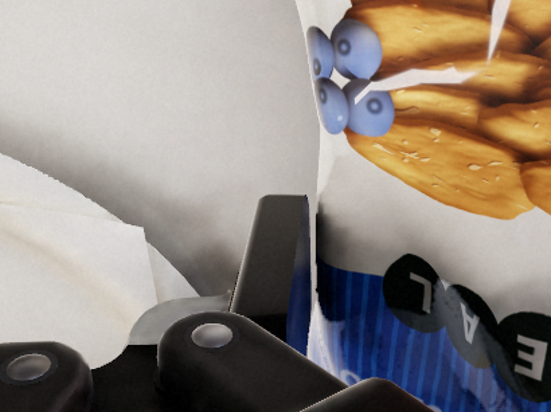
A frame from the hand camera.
(1) The spot at 126,206 or the spot at 370,193: which one is nearer the camera?
Solution: the spot at 370,193
(2) Check if the spot at 257,346 is closer to camera than the spot at 264,34. (Y/N)
Solution: Y
(3) Please tell me the depth of the spot at 417,358 as seen from the camera.
Solution: 5.7 in
(4) How far apart, point to point, are the spot at 264,34 and the spot at 417,358?
Solution: 2.4 in
(5) Not the pixel distance, the real one: how far is the spot at 395,220 from the spot at 257,346?
Solution: 1.3 in
(6) What is the Euclidean distance between the spot at 356,363 and the spot at 126,206?
Solution: 2.3 in
(7) What's the distance to the spot at 395,220 from the camera position?
Solution: 5.4 in
